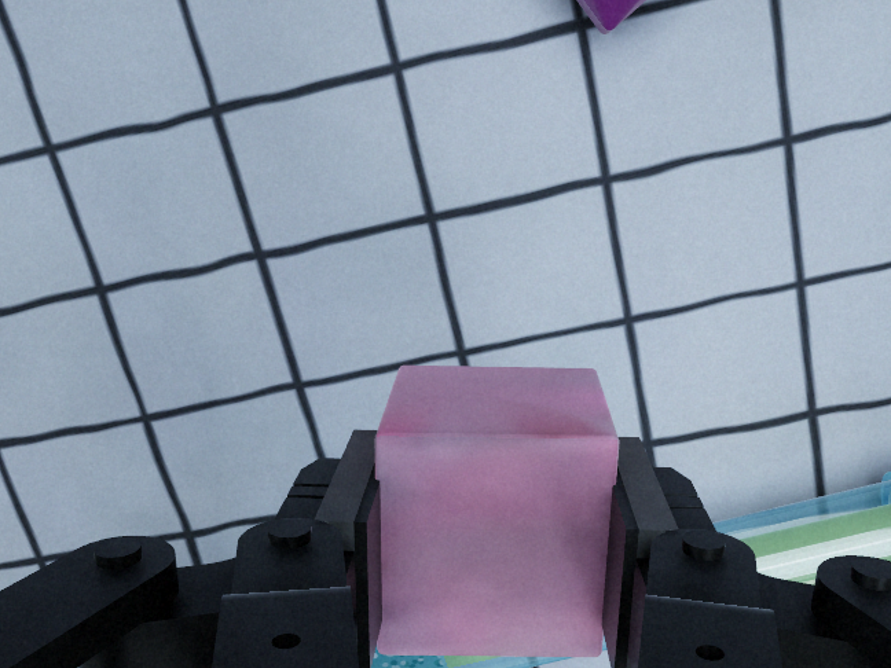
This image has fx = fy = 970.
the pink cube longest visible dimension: 4.6 centimeters
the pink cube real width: 3.2 centimeters
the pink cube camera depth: 13.5 centimeters
